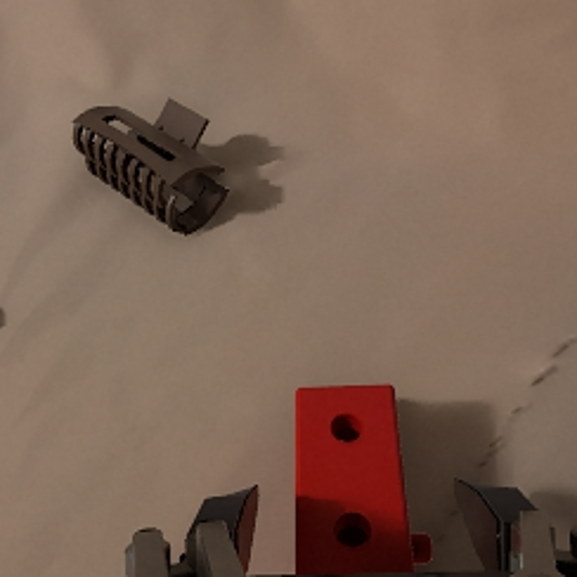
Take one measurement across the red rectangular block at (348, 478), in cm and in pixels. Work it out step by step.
Real size ≈ 3.4 cm
Edges: (295, 478), (403, 478)
Size in pixels = 403 - 295 = 108 px
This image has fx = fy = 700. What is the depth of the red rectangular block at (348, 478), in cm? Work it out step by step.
Distance = focal length * real size / size in pixels = 700 * 3.4 / 108 = 22.0 cm
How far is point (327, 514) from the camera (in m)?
0.214
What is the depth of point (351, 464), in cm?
22.4
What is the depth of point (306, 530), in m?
0.211
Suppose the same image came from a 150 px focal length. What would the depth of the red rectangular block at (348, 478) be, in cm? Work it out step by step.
Distance = focal length * real size / size in pixels = 150 * 3.4 / 108 = 4.7 cm
